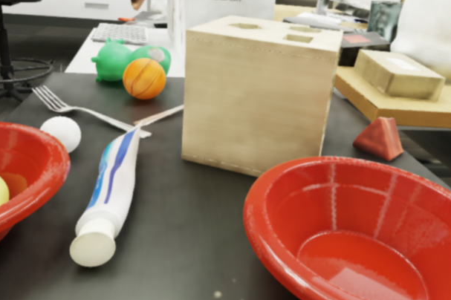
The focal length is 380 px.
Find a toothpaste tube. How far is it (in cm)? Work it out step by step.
Position in the image: (105, 194)
Edges: (98, 174), (134, 187)
Apparent size = √((134 − 98)² + (187 − 174)²) = 38 px
Physical size ≈ 3.1 cm
Depth = focal length × physical size / apparent size = 380 × 3.1 / 38 = 31.0 cm
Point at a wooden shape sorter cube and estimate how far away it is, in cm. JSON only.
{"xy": [282, 108], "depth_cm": 35.8}
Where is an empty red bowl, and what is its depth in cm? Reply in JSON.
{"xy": [398, 248], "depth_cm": 30.0}
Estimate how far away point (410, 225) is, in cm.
30.1
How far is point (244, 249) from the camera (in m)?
0.29
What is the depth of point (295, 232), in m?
0.30
